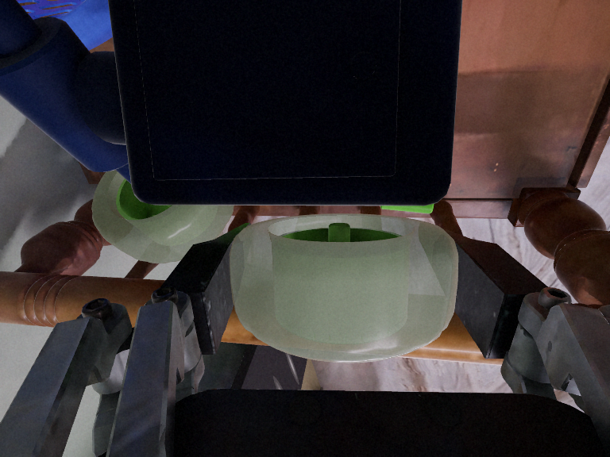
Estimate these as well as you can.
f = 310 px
What's the z-distance of pixel (10,206) from the camera?
Answer: 0.459 meters
Please tell me the depth of pixel (127,293) as seen from the camera.
Answer: 0.327 meters
distance camera pixel (575,231)
Answer: 0.371 meters
How far is pixel (315,153) from where the picture was taken?
Answer: 0.081 meters
Tell me the distance from the camera to pixel (578,111).
Answer: 0.397 meters
Let me know whether pixel (567,89) is farther from the camera than 0.95 meters. Answer yes or no.
Answer: no
